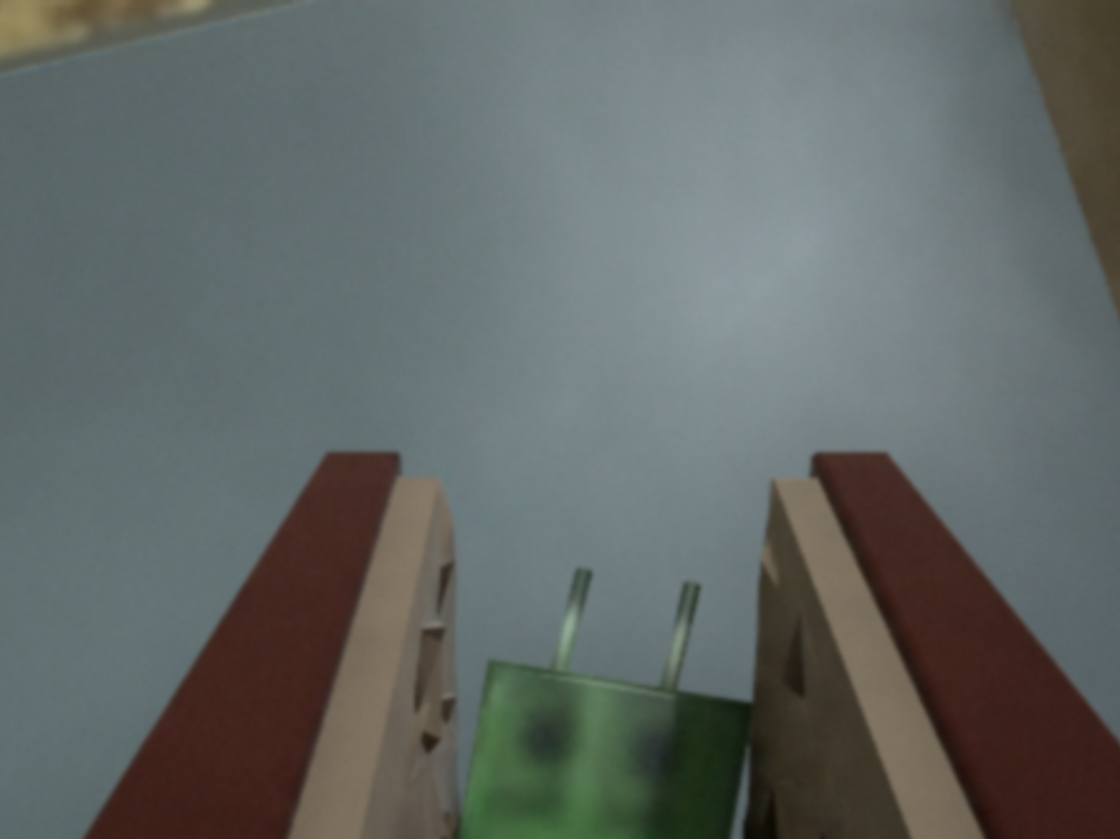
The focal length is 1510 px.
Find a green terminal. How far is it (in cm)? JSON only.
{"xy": [567, 789], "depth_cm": 7.0}
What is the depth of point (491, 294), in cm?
13.1
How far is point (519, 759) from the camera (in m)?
0.07
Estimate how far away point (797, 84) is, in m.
0.13
